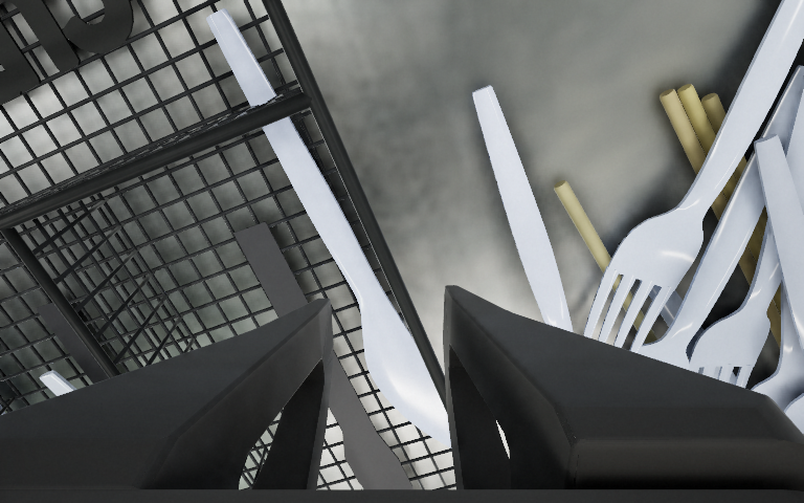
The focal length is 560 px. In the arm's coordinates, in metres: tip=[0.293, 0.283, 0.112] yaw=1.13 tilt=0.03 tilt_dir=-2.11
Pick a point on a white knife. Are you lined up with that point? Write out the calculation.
White knife: at (394, 357)
Where the gripper would land: (392, 267)
Error right in the image ≈ -0.002 m
Error up in the image ≈ -0.057 m
Image right, in the arm's axes = (cos(yaw), sin(yaw)) = (cos(1.13), sin(1.13)) = (0.427, 0.904)
Image up, in the arm's axes = (-sin(yaw), cos(yaw)) = (-0.904, 0.427)
Move = error right · image right + error up · image up = -0.002 · (0.427, 0.904) + (-0.057) · (-0.904, 0.427) = (0.051, -0.026) m
New position = tip + move = (0.293, 0.283) + (0.051, -0.026) = (0.344, 0.257) m
Length of the move = √(0.051² + (-0.026)²) = 0.057 m
Lined up (within 0.02 m)? 0.057 ≥ 0.02, so no
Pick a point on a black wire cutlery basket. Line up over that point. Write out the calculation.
Black wire cutlery basket: at (381, 472)
Where the gripper would land: (392, 267)
Error right in the image ≈ -0.007 m
Error up in the image ≈ -0.117 m
Image right, in the arm's axes = (cos(yaw), sin(yaw)) = (cos(1.13), sin(1.13)) = (0.427, 0.904)
Image up, in the arm's axes = (-sin(yaw), cos(yaw)) = (-0.904, 0.427)
Move = error right · image right + error up · image up = -0.007 · (0.427, 0.904) + (-0.117) · (-0.904, 0.427) = (0.103, -0.056) m
New position = tip + move = (0.293, 0.283) + (0.103, -0.056) = (0.396, 0.227) m
Length of the move = √(0.103² + (-0.056)²) = 0.117 m
Lined up already (within 0.02 m)? 0.117 ≥ 0.02, so no
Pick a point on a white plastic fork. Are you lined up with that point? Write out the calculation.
White plastic fork: at (650, 261)
Where the gripper would land: (392, 267)
Error right in the image ≈ 0.085 m
Error up in the image ≈ -0.018 m
Image right, in the arm's axes = (cos(yaw), sin(yaw)) = (cos(1.13), sin(1.13)) = (0.427, 0.904)
Image up, in the arm's axes = (-sin(yaw), cos(yaw)) = (-0.904, 0.427)
Move = error right · image right + error up · image up = 0.085 · (0.427, 0.904) + (-0.018) · (-0.904, 0.427) = (0.053, 0.069) m
New position = tip + move = (0.293, 0.283) + (0.053, 0.069) = (0.346, 0.352) m
Length of the move = √(0.053² + 0.069²) = 0.087 m
Lined up (within 0.02 m)? 0.087 ≥ 0.02, so no
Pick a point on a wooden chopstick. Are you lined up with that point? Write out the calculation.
Wooden chopstick: at (678, 121)
Where the gripper would land: (392, 267)
Error right in the image ≈ 0.085 m
Error up in the image ≈ 0.029 m
Image right, in the arm's axes = (cos(yaw), sin(yaw)) = (cos(1.13), sin(1.13)) = (0.427, 0.904)
Image up, in the arm's axes = (-sin(yaw), cos(yaw)) = (-0.904, 0.427)
Move = error right · image right + error up · image up = 0.085 · (0.427, 0.904) + 0.029 · (-0.904, 0.427) = (0.010, 0.089) m
New position = tip + move = (0.293, 0.283) + (0.010, 0.089) = (0.303, 0.372) m
Length of the move = √(0.010² + 0.089²) = 0.090 m
Lined up (within 0.02 m)? 0.090 ≥ 0.02, so no
